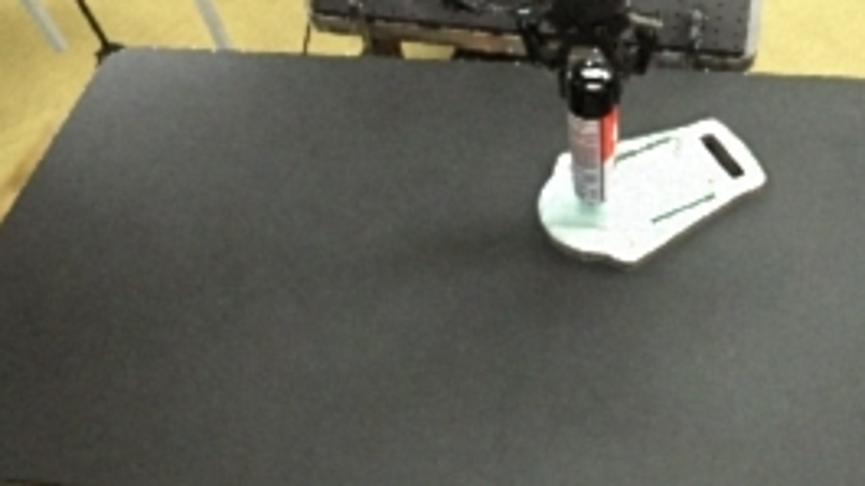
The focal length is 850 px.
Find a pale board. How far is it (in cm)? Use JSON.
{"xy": [660, 190], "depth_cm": 106.1}
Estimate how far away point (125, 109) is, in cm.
121.6
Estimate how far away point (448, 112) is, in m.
1.19
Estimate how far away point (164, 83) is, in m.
1.24
